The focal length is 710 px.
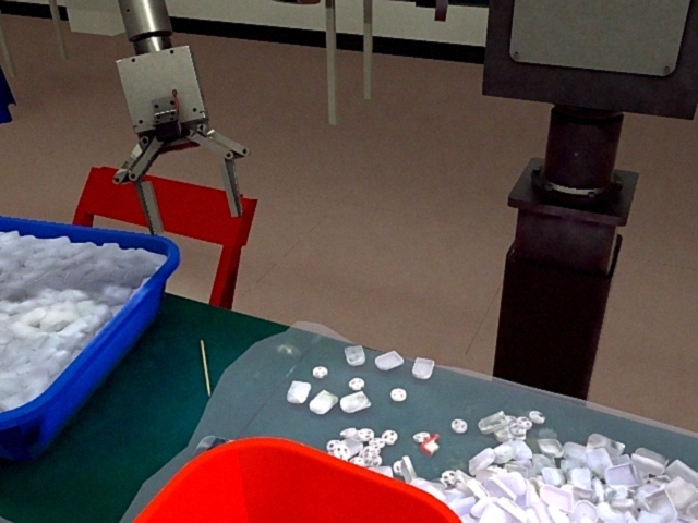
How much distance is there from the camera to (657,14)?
0.85 metres

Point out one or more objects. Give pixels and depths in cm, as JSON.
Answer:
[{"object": "blue tray", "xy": [104, 354], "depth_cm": 83.6}, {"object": "translucent plastic cover", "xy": [497, 421], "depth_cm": 78.9}]

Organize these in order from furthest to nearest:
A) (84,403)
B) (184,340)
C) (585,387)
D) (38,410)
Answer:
1. (585,387)
2. (184,340)
3. (84,403)
4. (38,410)

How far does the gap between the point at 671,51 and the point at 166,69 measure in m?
0.60

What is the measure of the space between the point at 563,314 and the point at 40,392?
0.75m

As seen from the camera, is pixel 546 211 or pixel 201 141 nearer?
pixel 201 141

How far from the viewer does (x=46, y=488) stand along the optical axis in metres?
0.73

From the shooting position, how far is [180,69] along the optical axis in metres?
0.78

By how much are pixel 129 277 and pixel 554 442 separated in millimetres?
556

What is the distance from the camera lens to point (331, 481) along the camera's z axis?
595 mm

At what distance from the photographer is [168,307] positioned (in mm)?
1011

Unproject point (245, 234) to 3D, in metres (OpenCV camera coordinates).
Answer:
(-0.200, -0.052, 1.373)

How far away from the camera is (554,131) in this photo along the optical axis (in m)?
1.02

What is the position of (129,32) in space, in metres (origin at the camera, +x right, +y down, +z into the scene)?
(-0.241, -0.251, 0.776)

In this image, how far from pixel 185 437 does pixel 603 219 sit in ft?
2.07

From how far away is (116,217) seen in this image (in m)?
1.44

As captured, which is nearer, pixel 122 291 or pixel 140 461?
pixel 140 461

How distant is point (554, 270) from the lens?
3.516 ft
